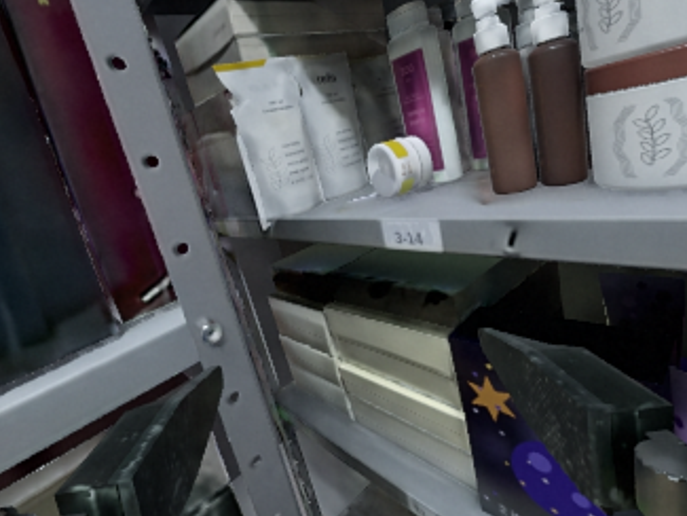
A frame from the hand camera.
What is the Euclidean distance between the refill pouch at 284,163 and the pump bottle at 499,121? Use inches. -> 10.0 inches
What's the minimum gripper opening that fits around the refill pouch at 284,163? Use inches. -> 3.2 inches
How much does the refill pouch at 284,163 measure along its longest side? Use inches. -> 7.4 inches
